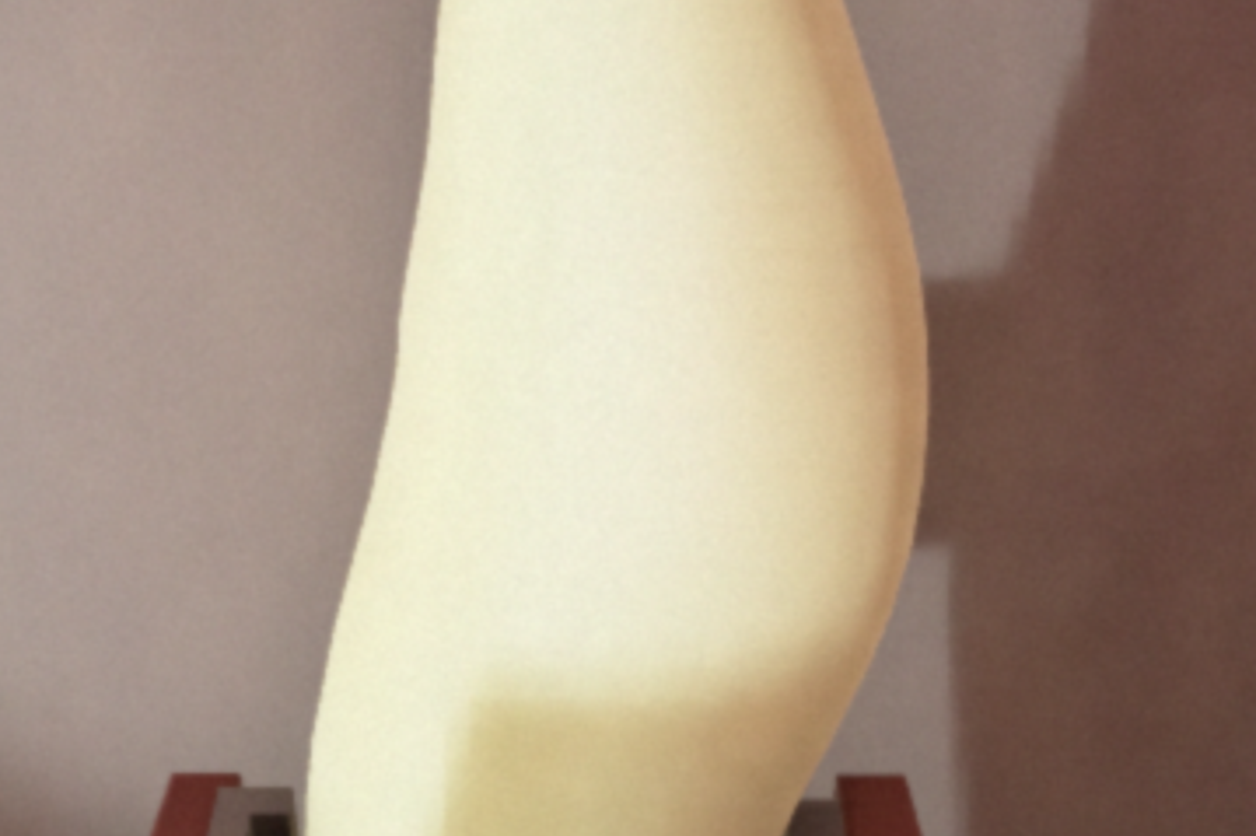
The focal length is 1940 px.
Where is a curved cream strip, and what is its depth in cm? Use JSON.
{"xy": [634, 155], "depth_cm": 8.5}
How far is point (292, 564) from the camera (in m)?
0.147
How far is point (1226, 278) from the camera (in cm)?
14.9
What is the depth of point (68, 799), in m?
0.150
